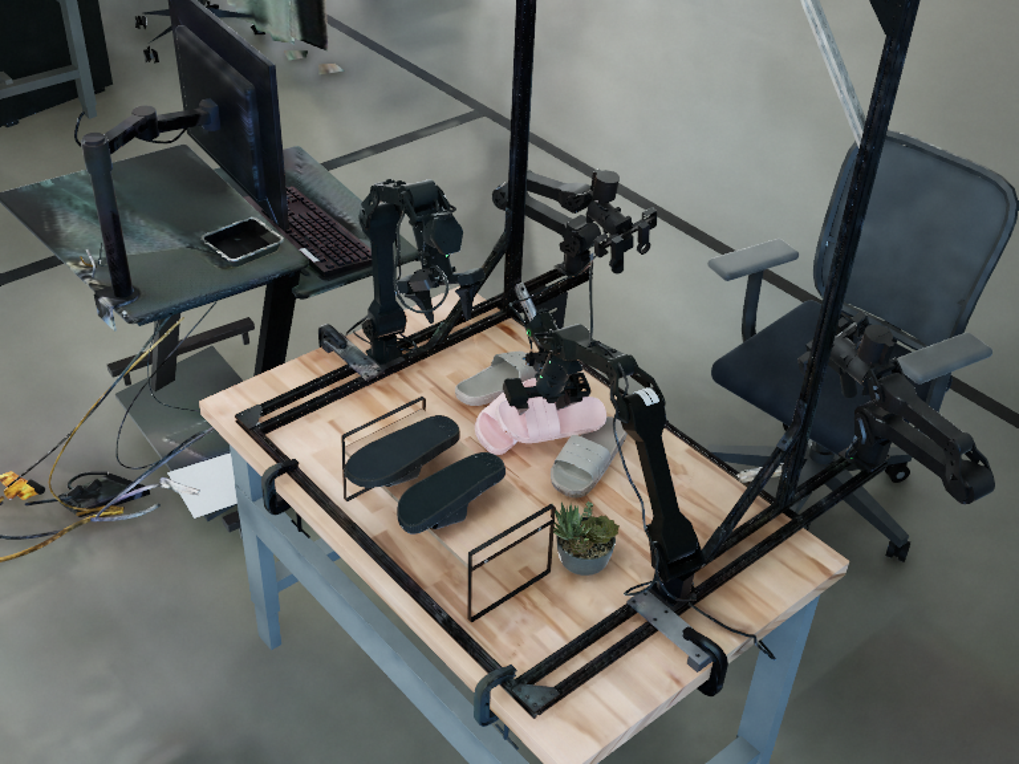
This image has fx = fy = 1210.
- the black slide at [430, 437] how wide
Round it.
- Roughly 0.1 m
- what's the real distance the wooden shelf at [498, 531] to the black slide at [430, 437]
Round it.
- Roughly 0.2 m
